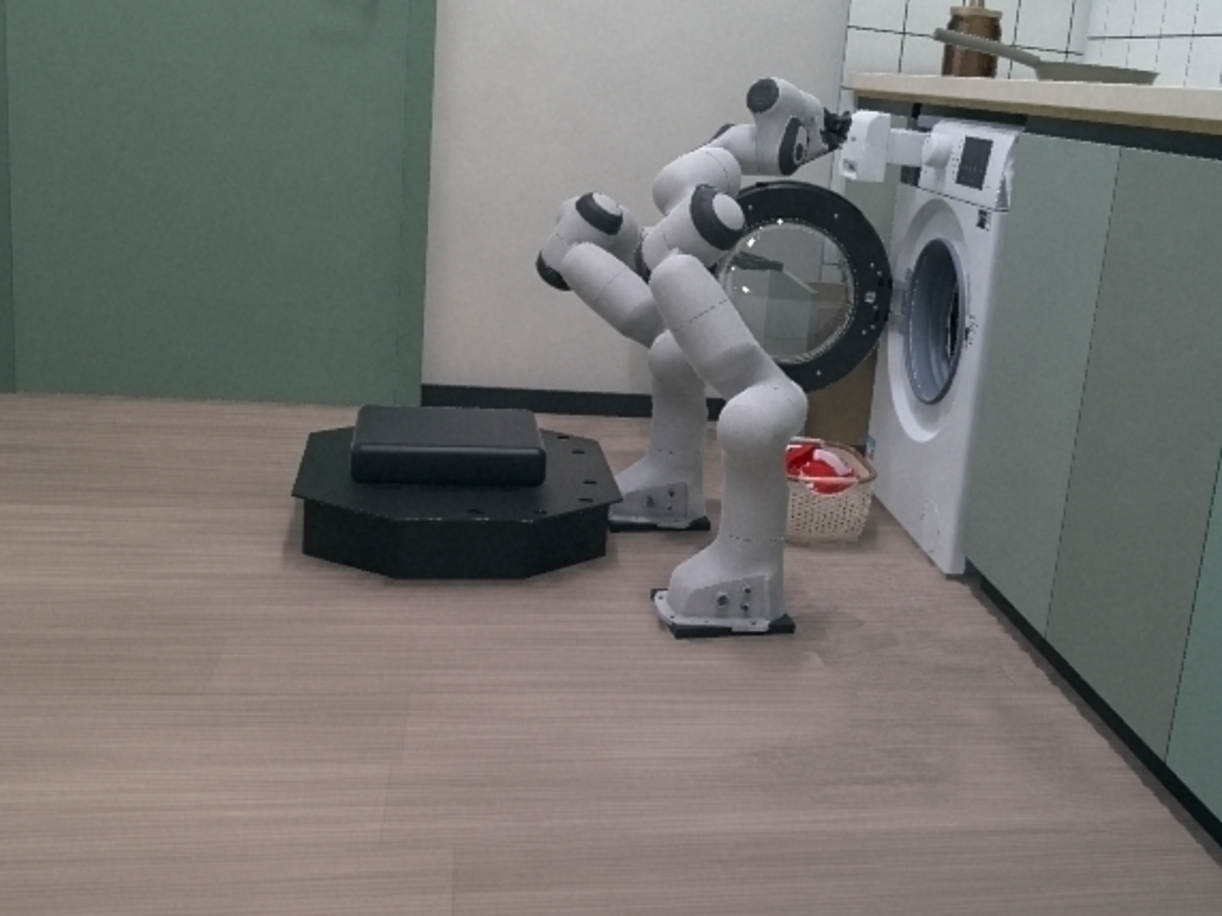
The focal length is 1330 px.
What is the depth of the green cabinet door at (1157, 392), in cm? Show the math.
Physical span ≈ 76.7 cm
Edges: (1106, 703), (1197, 158)
Span in pixels = sqrt((1197 - 1106)^2 + (703 - 158)^2) = 553 px
Depth = focal length * physical span / span in pixels = 1330 * 76.7 / 553 = 184.5 cm
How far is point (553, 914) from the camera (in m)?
1.402
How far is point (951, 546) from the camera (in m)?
2.491
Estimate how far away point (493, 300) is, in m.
3.314
